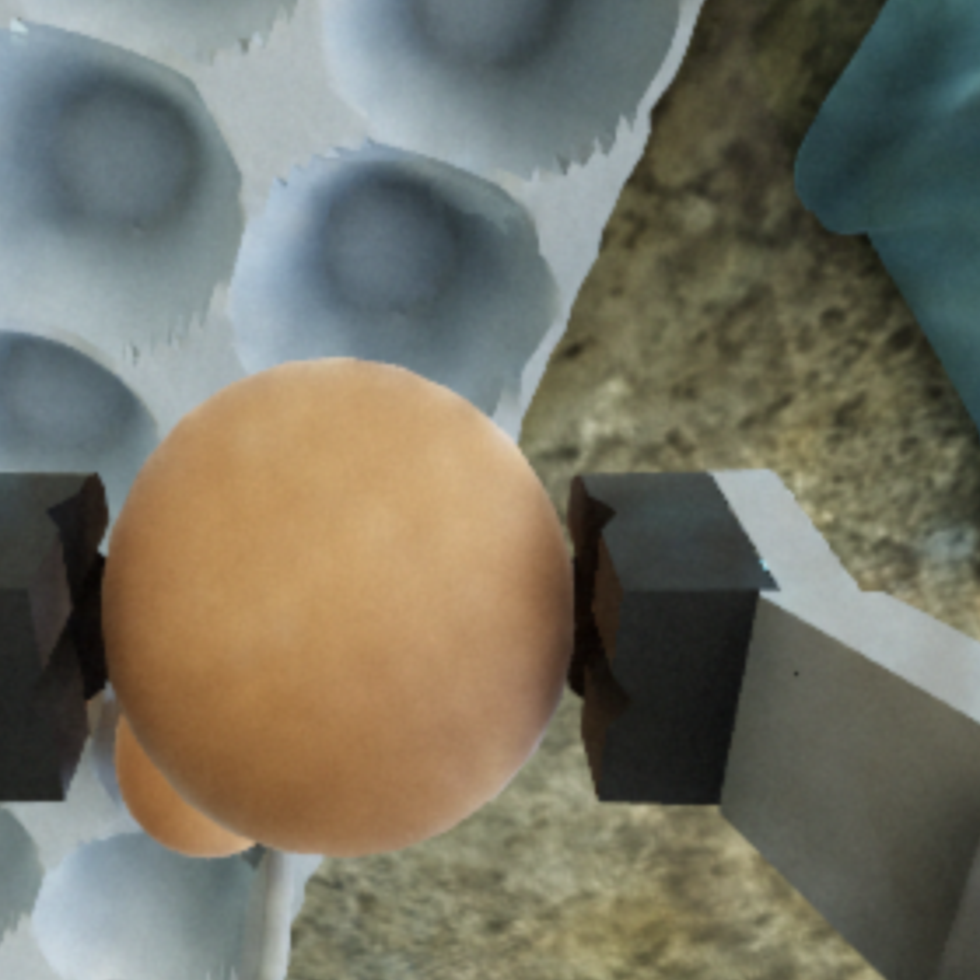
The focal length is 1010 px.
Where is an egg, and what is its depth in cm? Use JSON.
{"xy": [348, 652], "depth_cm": 6.0}
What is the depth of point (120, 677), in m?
0.069
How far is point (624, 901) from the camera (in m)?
0.257
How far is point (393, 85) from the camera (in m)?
0.157
